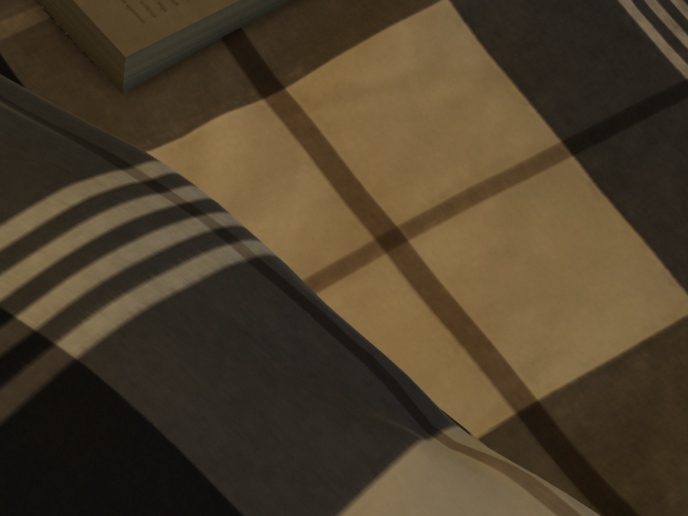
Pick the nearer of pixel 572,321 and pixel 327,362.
Pixel 327,362
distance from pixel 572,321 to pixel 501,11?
~13.4 cm
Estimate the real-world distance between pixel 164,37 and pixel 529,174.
~13.8 cm
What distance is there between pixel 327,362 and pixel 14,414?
~8.5 cm
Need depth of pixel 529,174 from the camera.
~76.4 cm
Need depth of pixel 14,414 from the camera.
~42.3 cm
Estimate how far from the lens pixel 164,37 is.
~76.1 cm
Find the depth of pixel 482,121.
~77.4 cm
